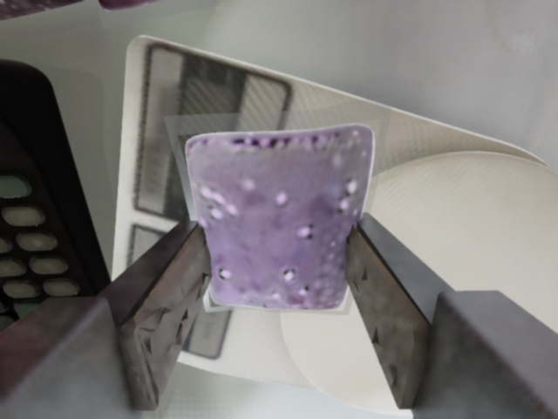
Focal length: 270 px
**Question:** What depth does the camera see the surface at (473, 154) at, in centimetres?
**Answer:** ~9.7 centimetres

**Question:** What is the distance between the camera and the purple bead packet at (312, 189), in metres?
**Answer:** ~0.058 metres

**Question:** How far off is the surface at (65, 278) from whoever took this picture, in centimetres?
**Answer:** ~13.9 centimetres

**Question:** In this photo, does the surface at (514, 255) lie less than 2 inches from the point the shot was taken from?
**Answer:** nope

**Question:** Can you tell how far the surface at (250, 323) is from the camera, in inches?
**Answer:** ~5.3 inches

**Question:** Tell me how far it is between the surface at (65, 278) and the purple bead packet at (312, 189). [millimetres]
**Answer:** ~147 millimetres

